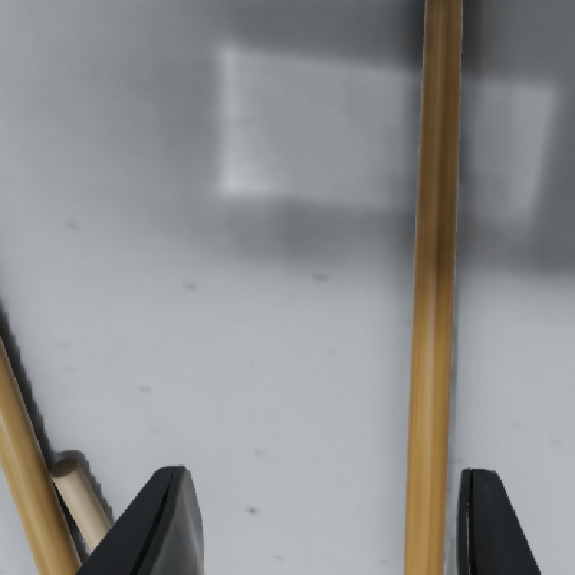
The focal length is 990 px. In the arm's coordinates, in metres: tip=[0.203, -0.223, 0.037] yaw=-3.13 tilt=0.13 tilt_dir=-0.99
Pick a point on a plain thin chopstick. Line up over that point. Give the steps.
Plain thin chopstick: at (86, 523)
Where the gripper would land: (357, 324)
Offset right in the image ≈ -0.046 m
Offset up in the image ≈ -0.040 m
Image right, in the arm's axes = (cos(yaw), sin(yaw)) = (cos(-3.13), sin(-3.13)) = (-1.000, -0.012)
Image up, in the arm's axes = (-sin(yaw), cos(yaw)) = (0.012, -1.000)
Move = offset right × image right + offset up × image up = -0.046 × (-1.000, -0.012) + (-0.040) × (0.012, -1.000) = (0.046, 0.041) m
Target = tip + move = (0.203, -0.223) + (0.046, 0.041) = (0.249, -0.182) m
Distance to move = √(0.046² + 0.041²) = 0.062 m
Lined up to begin with (within 0.02 m)? 0.062 ≥ 0.02, so no
